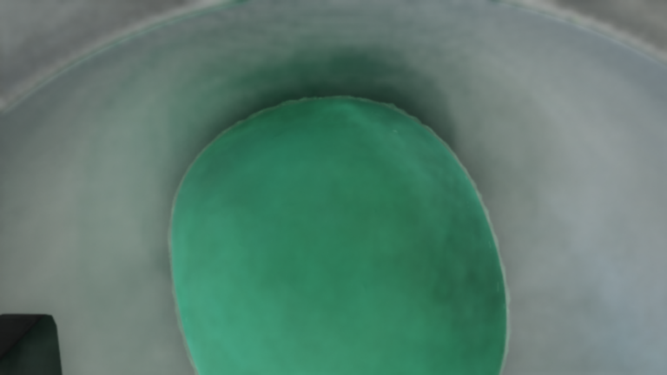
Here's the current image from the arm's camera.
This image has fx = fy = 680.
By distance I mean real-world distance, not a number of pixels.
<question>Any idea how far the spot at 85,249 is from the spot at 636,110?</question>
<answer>10.3 cm</answer>
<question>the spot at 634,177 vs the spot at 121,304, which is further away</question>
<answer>The spot at 121,304</answer>
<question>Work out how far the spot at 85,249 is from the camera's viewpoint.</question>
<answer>13.4 cm</answer>
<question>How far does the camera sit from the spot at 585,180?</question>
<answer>12.9 cm</answer>
